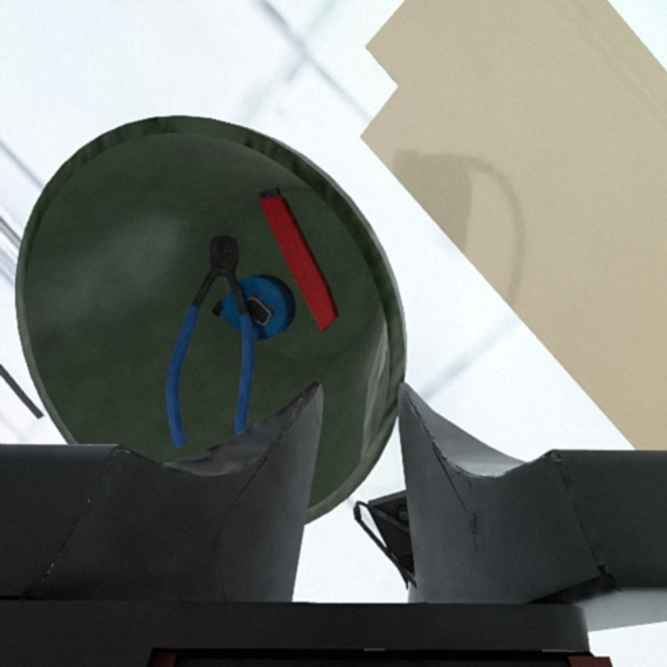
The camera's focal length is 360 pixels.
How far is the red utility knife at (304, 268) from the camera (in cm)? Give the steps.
True span ≈ 14.0 cm
Edge pixels: (265, 190), (332, 322)
Span in the image = √((332 − 265)² + (322 − 190)²) = 148 px
Depth = focal length × true span / span in the image = 360 × 14.0 / 148 = 34.1 cm
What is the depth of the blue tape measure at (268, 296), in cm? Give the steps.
True span ≈ 6.0 cm
Edge pixels: (262, 274), (278, 334)
Span in the image = √((278 − 262)² + (334 − 274)²) = 62 px
Depth = focal length × true span / span in the image = 360 × 6.0 / 62 = 34.8 cm
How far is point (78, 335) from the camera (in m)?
0.253
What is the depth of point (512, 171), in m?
0.303
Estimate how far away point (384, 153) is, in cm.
32.0
